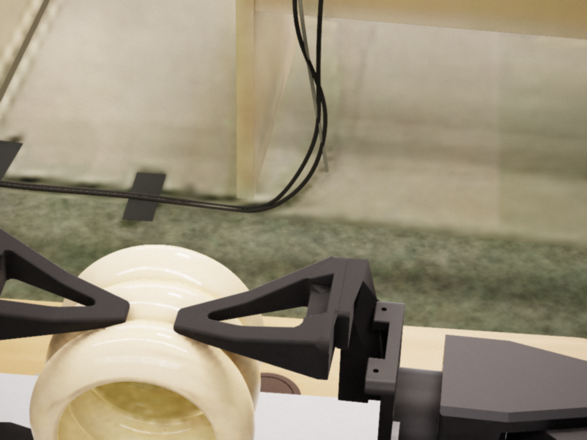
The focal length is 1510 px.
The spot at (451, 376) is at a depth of 67.5 centimeters.
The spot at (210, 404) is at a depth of 67.3 centimeters.
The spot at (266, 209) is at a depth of 238.0 centimeters.
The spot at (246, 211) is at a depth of 238.6 centimeters.
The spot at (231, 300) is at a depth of 68.7 centimeters.
